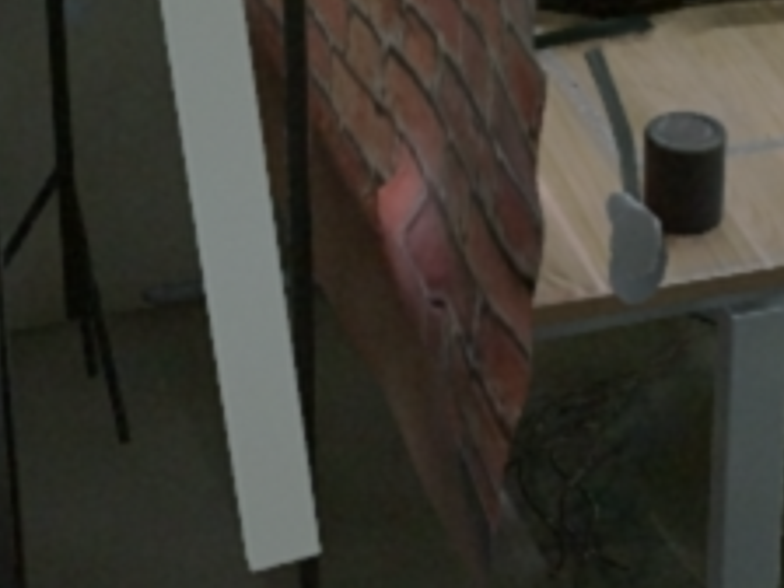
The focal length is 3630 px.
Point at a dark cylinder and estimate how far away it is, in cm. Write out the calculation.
Position in the image: (673, 162)
Edge pixels: (686, 112), (686, 237)
Size in pixels = 237 - 112 = 125 px
Physical size ≈ 12.6 cm
Distance = focal length × physical size / size in pixels = 3630 × 12.6 / 125 = 365.9 cm
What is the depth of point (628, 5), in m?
4.026
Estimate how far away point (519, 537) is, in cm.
466.6
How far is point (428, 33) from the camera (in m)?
3.522
